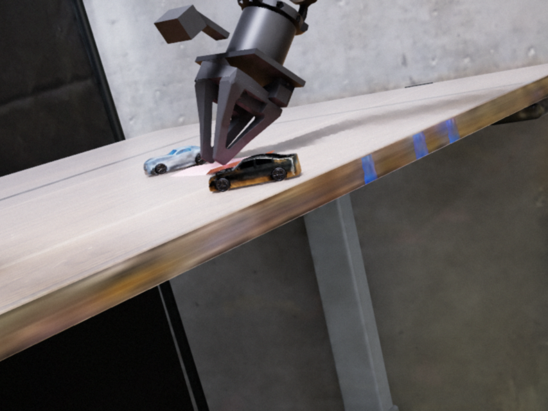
Which has the lower depth value, pixel (260, 228) or pixel (322, 146)?
pixel (260, 228)

Which has the lower depth value, the black toy car at (268, 170) or pixel (370, 244)?
the black toy car at (268, 170)

Which has the lower depth value, pixel (192, 180) or pixel (536, 372)?
pixel (192, 180)

Which has the lower depth value, pixel (260, 71) or pixel (502, 295)?
pixel (260, 71)

